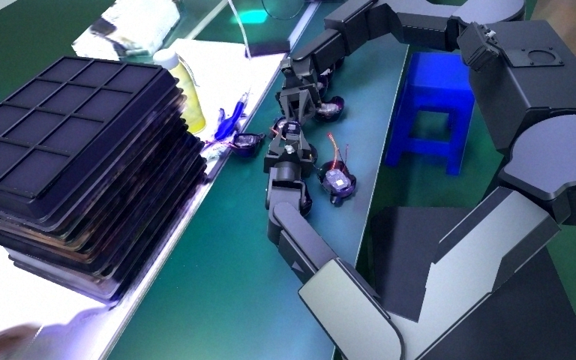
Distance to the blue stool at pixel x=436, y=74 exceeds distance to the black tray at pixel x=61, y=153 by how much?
1026 millimetres

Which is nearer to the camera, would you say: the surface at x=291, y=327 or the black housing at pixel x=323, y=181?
the surface at x=291, y=327

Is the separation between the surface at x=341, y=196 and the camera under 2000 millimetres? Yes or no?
yes

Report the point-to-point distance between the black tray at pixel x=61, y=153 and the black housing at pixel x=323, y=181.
538 millimetres

